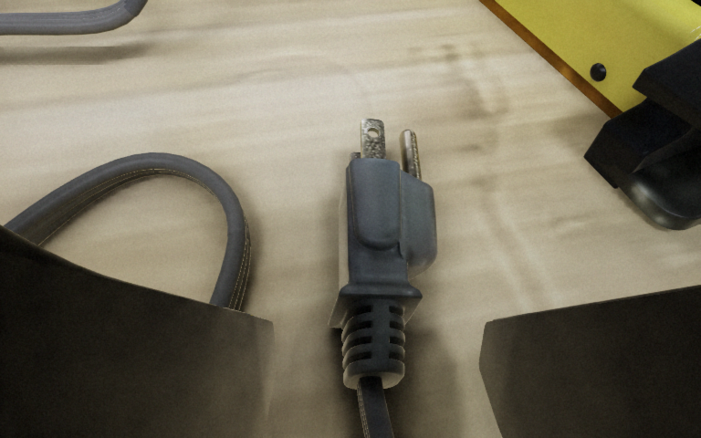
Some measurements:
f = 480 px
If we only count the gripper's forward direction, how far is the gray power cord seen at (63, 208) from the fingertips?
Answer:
Approximately 3.7 cm
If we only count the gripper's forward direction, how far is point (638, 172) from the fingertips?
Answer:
Approximately 5.7 cm
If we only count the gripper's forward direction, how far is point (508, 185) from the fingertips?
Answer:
Approximately 5.9 cm
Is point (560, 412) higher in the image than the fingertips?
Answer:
Nope
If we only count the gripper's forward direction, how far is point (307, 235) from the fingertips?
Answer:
Approximately 4.0 cm
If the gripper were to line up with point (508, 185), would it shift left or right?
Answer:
Right
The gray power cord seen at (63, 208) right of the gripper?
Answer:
Nope
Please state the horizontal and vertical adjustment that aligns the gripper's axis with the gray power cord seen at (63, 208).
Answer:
Left: 7.9 cm; up: 1.1 cm
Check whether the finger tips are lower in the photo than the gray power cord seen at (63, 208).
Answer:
Yep
